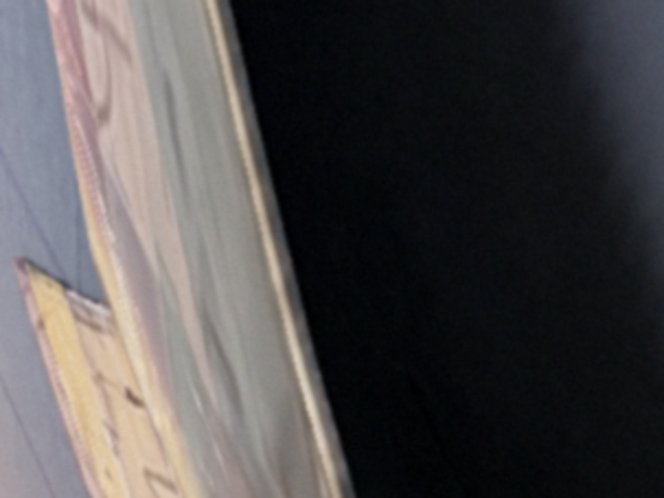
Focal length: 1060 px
**Question:** Along the optical axis, what's the offset from pixel (303,347) to pixel (44,194)? I need it in cm. Round it. Don't use digits.
**Answer:** seventeen centimetres

**Question:** Tell me the distance from the camera to pixel (257,477). I need it in cm. Round it. Don't use digits.
**Answer:** ten centimetres

**Question:** Range to pixel (380,251)? I need it in cm. Round it. Don't use digits.
**Answer:** eleven centimetres

**Question:** Which one's further back, pixel (452,321) or pixel (242,216)?
**Answer:** pixel (452,321)

